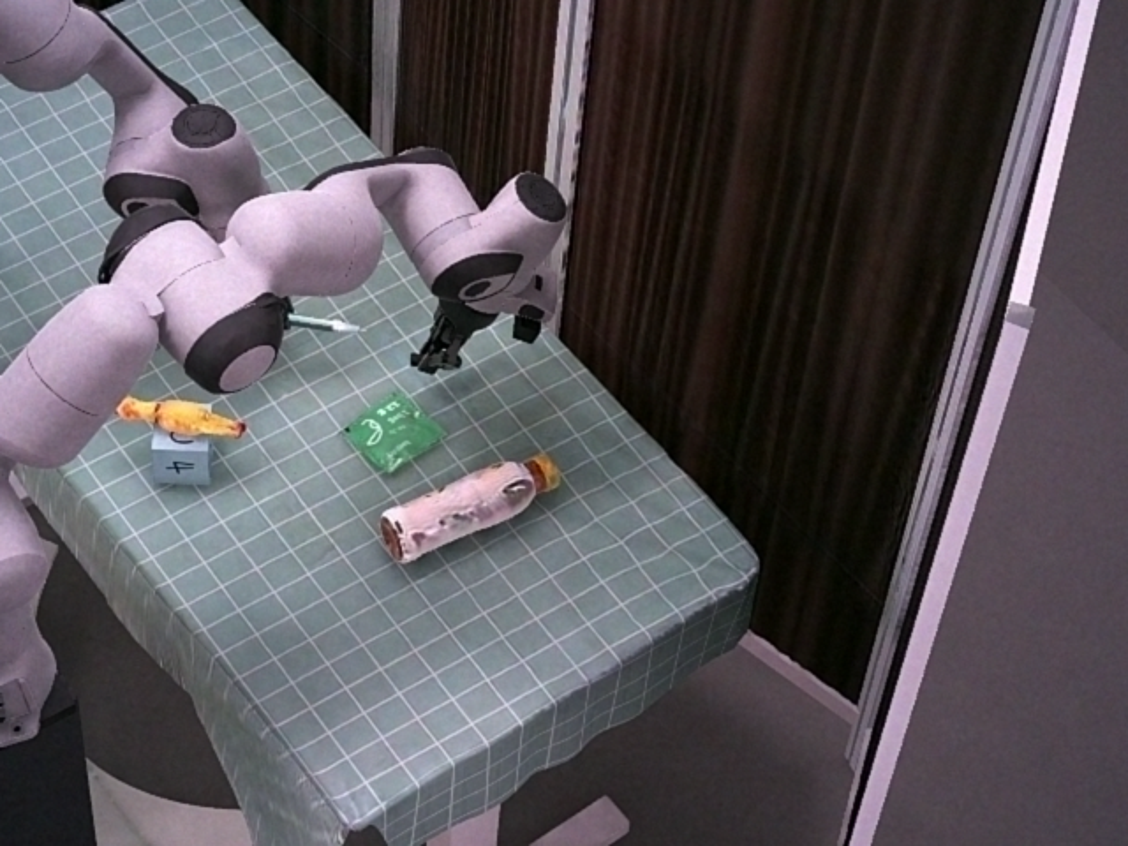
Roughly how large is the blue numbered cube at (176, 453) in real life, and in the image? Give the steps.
Physical size: about 6.9 cm
Opposite edges: (151, 451), (211, 456)
Size in the image = sqrt((211 - 151)^2 + (456 - 451)^2) = 60 px
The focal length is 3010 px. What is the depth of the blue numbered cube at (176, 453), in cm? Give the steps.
Distance = focal length * physical size / size in the image = 3010 * 6.9 / 60 = 346.1 cm
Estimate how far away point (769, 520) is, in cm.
403.0
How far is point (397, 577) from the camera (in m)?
3.512
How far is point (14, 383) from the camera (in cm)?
302.3
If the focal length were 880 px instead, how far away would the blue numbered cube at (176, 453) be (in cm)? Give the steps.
Distance = focal length * physical size / size in the image = 880 * 6.9 / 60 = 101.2 cm
